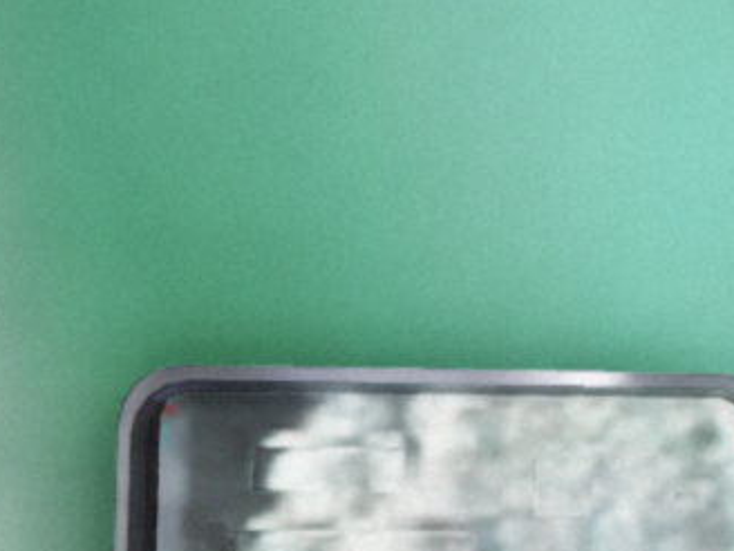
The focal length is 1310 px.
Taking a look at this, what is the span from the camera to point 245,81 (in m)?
0.17

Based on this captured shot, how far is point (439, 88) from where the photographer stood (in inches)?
6.79

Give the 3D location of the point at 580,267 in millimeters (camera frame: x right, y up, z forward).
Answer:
(28, 1, 168)

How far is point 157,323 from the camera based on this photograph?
0.551 ft

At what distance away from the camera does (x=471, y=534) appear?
0.485 feet

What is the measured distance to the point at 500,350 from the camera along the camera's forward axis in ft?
0.55

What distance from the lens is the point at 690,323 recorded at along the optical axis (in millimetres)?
167

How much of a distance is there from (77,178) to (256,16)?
0.100 ft

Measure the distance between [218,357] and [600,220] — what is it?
52 millimetres

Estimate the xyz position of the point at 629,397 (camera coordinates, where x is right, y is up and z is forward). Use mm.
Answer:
(31, -14, 152)

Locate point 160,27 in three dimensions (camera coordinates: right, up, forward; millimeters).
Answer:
(-26, 31, 174)

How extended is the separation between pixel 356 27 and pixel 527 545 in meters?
0.07

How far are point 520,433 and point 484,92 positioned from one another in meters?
0.05

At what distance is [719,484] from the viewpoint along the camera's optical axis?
0.15 metres

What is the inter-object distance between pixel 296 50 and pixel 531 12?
3.1 centimetres

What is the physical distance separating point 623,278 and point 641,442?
0.083ft

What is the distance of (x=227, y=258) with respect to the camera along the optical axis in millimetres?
169

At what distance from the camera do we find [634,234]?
16.9 centimetres
